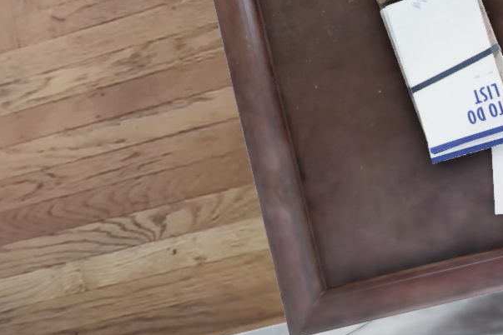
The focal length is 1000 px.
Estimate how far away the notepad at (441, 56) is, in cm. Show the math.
Physical span ≈ 8.0 cm
Edge pixels: (401, 71), (495, 38)
Apparent span = sqrt((495 - 401)^2 + (71 - 38)^2) = 100 px
Distance = focal length * physical span / apparent span = 1000 * 8.0 / 100 = 80.0 cm
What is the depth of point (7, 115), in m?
1.65
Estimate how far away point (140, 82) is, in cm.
160.2
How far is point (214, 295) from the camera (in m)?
1.54
